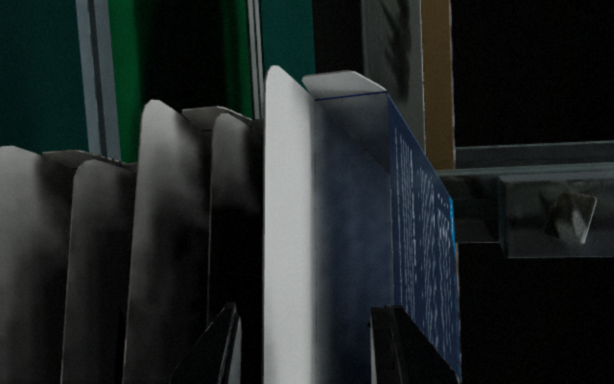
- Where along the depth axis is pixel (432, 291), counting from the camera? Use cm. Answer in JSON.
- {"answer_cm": 18.6}
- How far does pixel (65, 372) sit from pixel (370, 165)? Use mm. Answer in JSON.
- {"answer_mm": 103}
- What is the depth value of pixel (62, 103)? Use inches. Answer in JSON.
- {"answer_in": 14.7}
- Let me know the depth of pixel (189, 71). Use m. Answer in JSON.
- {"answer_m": 0.568}
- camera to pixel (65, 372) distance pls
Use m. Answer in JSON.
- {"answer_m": 0.127}
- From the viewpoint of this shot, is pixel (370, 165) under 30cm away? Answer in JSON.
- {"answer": true}
